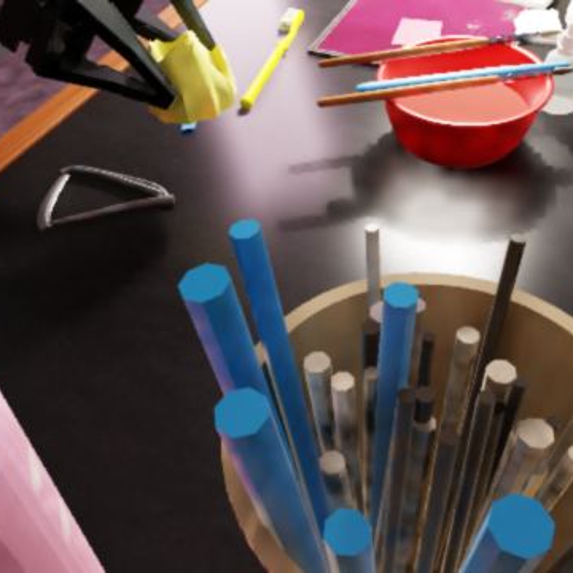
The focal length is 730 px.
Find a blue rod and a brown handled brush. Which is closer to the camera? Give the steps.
Blue rod: pixel (237, 424), depth ≈ 13.3 cm
Brown handled brush: pixel (393, 53), depth ≈ 49.6 cm
Depths: 13.3 < 49.6
Closer: blue rod
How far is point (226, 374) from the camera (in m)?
0.159
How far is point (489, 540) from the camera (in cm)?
10.9
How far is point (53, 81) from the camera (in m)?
2.138
